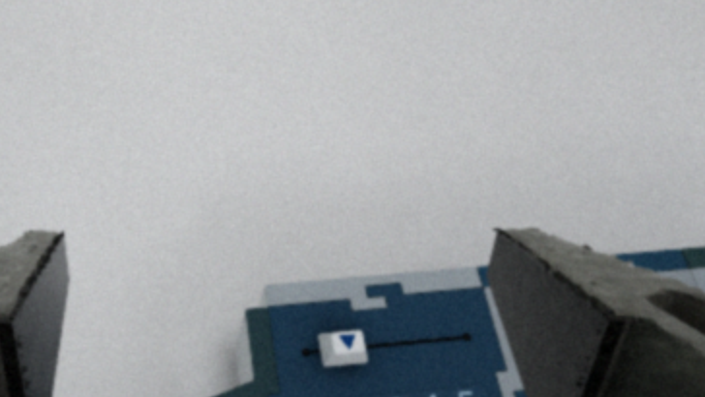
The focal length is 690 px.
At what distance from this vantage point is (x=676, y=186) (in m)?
0.487

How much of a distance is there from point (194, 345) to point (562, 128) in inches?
10.95

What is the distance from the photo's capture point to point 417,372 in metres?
0.316

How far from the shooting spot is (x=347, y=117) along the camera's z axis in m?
0.458

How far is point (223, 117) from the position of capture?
438 millimetres

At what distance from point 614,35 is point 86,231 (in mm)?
391

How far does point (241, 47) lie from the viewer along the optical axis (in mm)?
463

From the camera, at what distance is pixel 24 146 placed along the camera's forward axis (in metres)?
0.399

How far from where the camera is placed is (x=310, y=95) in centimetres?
45.9

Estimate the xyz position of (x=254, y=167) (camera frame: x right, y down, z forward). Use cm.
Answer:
(-6.2, -1.9, 42.8)

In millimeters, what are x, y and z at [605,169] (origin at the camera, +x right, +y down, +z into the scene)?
(154, -20, 481)

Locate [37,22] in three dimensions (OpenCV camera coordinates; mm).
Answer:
(-217, -122, 437)

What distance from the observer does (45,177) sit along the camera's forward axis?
395 mm

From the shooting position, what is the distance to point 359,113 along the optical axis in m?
0.461
